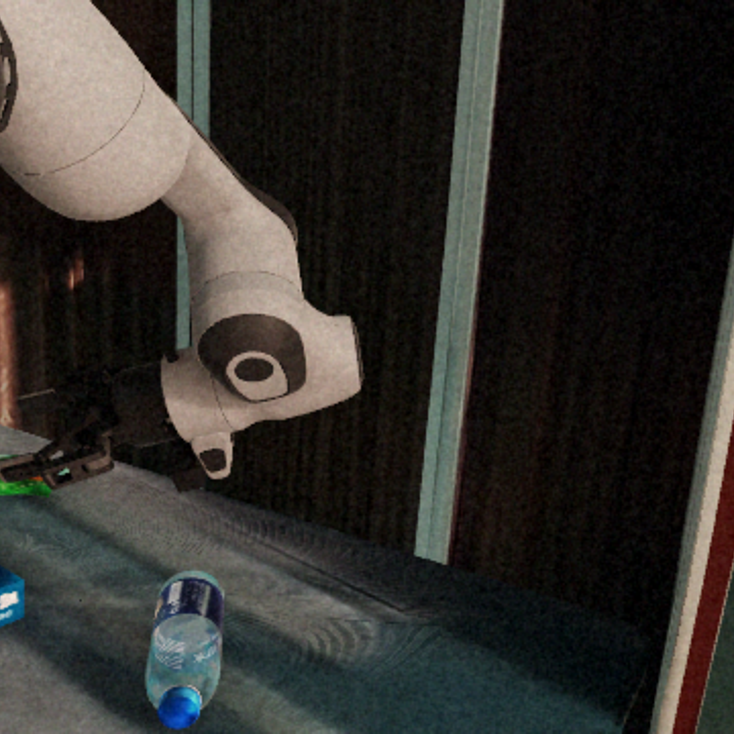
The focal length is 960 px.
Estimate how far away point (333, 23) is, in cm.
143.7
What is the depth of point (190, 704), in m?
0.85
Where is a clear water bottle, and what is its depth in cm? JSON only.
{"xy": [180, 637], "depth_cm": 90.2}
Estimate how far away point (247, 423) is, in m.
0.89
